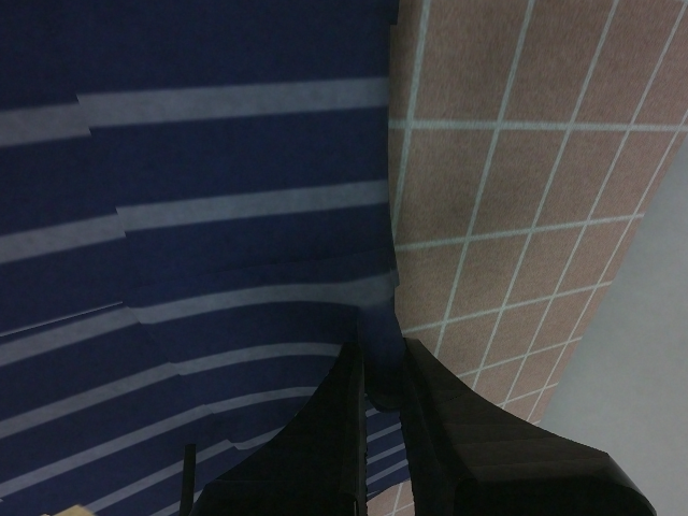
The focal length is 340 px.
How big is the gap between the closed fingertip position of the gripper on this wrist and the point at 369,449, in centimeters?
8.7

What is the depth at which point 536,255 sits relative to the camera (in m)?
0.174

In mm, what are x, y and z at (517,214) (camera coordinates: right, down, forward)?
(79, -20, 154)

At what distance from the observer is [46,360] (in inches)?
3.89

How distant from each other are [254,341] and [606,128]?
0.172 metres

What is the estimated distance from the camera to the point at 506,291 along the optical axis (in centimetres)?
18.0

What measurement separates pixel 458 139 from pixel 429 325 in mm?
89

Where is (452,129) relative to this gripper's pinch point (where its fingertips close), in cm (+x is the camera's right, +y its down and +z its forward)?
(2.6, -8.1, 0.6)

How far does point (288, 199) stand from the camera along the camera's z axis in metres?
0.095

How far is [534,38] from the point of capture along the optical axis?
11.5 cm

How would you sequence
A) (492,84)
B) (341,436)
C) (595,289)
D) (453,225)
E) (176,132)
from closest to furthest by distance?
(341,436), (176,132), (492,84), (453,225), (595,289)

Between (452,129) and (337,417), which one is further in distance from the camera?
(452,129)

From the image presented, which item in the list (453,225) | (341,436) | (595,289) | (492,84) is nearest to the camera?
(341,436)

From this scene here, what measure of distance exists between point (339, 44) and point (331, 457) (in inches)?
3.37

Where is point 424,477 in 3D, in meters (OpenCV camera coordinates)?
(0.016, 0.043, 0.067)

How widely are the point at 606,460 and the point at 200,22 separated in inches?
4.05

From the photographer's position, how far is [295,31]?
77mm

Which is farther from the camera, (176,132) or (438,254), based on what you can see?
(438,254)

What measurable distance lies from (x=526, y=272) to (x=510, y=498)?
160 millimetres

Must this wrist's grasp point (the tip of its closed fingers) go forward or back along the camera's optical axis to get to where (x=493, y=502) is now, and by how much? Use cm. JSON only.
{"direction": "back", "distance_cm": 7.5}

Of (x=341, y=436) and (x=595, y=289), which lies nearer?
(x=341, y=436)

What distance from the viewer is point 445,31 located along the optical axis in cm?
10.3

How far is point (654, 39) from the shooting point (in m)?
0.135

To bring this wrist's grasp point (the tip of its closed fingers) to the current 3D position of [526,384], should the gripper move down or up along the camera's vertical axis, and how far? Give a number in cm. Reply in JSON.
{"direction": "down", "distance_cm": 5.4}

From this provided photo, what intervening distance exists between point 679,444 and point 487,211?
19.4 centimetres

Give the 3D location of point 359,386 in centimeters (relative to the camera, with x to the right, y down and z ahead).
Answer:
(0.4, 3.1, 8.3)

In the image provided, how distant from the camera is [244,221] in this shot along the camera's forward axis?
95mm
